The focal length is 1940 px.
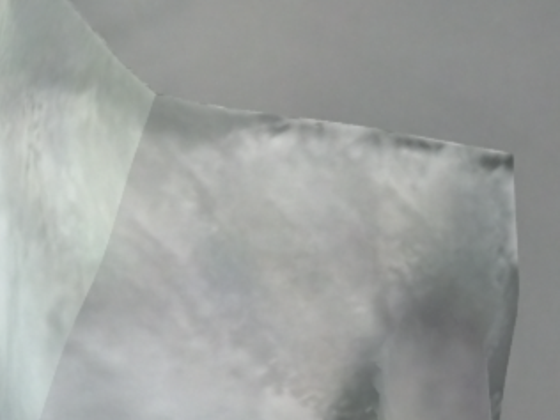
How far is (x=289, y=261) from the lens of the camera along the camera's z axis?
6.20 inches

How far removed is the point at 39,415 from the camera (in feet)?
0.512

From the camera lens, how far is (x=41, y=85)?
16.0cm

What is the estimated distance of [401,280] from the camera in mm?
162

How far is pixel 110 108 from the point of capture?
0.151 metres

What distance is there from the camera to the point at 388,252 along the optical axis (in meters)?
0.161

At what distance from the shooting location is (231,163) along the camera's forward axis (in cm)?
15.0

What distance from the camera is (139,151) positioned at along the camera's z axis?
148mm
